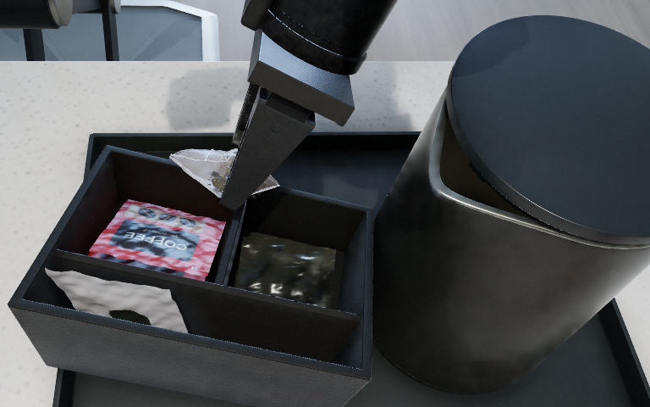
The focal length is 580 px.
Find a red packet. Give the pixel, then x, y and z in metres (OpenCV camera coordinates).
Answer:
[190, 253], at (-0.076, 0.028, 0.327)

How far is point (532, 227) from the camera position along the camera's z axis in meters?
0.210

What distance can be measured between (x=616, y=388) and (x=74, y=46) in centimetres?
125.6

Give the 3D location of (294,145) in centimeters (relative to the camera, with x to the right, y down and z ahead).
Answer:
(-1.4, -2.6, 25.8)

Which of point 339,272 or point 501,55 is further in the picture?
point 339,272

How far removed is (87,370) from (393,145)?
0.861 ft

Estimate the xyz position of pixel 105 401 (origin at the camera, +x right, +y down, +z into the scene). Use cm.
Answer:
(-12.4, 11.1, 32.4)

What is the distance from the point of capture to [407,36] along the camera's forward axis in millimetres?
1794

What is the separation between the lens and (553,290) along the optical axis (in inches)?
9.38

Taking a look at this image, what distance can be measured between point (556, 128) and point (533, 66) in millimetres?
33

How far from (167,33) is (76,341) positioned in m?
1.175

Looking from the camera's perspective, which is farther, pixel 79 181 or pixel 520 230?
pixel 79 181

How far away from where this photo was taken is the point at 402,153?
0.446m

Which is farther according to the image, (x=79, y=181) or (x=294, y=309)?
(x=79, y=181)

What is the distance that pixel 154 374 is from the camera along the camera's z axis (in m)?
0.299

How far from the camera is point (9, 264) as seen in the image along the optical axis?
365mm

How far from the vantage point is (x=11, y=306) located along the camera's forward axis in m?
0.243

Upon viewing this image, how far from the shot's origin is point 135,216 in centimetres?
34.9
